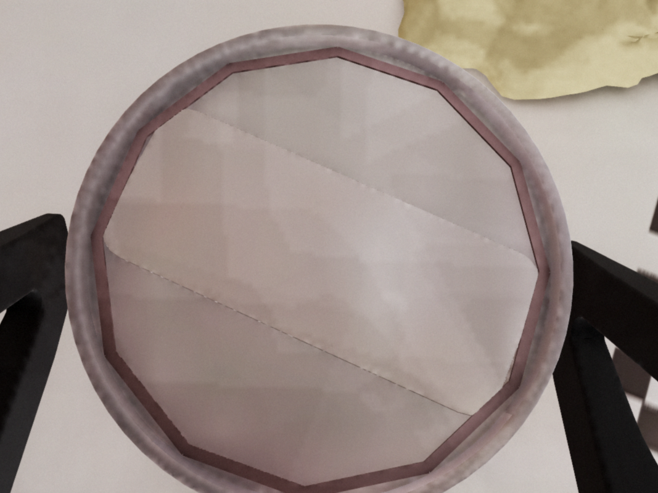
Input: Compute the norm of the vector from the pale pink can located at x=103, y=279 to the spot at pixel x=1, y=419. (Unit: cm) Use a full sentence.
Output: Between the pale pink can located at x=103, y=279 and the spot at pixel x=1, y=419, the distance is 3.5 centimetres.
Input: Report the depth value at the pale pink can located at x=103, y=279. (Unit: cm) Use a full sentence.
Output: Looking through the camera, the pale pink can located at x=103, y=279 is about 7.7 centimetres away.
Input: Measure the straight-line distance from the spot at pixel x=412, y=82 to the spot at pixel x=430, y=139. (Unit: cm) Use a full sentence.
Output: distance from the spot at pixel x=412, y=82 to the spot at pixel x=430, y=139 is roughly 0.9 centimetres
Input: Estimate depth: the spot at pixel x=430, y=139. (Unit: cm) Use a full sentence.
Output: The photo places the spot at pixel x=430, y=139 at a depth of 8.4 centimetres.
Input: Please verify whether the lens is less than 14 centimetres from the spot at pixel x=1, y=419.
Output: Yes.
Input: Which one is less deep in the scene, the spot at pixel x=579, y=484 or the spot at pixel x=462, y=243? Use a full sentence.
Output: In the depth comparison of the spot at pixel x=579, y=484 and the spot at pixel x=462, y=243, the closer one is the spot at pixel x=462, y=243.
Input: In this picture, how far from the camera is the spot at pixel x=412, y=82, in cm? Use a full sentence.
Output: The photo places the spot at pixel x=412, y=82 at a depth of 8.6 centimetres.
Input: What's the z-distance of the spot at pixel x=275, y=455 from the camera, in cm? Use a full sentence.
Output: From the lens, the spot at pixel x=275, y=455 is about 7.4 centimetres away.
